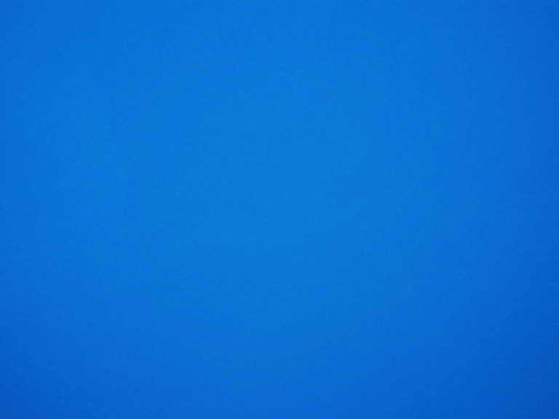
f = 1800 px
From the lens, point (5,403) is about 41.5 centimeters away.
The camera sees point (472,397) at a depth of 39.2 centimeters.
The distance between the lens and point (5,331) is 41.0 centimeters.
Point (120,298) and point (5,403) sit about 3.9 centimeters from each other.
